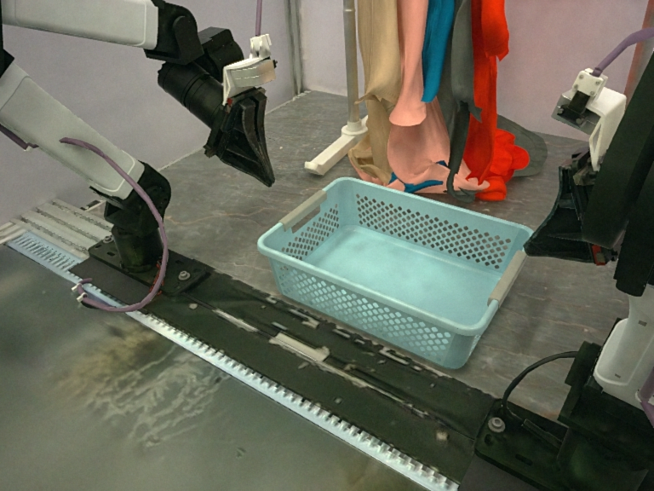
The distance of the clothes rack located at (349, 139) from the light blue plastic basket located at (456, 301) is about 49.3 centimeters.
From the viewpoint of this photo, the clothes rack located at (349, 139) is 102.9 centimeters away.
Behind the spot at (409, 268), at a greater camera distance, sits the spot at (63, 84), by 15.9 centimeters.
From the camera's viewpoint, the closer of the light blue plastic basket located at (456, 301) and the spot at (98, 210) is the light blue plastic basket located at (456, 301).
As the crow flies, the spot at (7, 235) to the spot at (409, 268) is 66.6 centimeters.
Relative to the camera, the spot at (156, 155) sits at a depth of 108.9 centimeters.
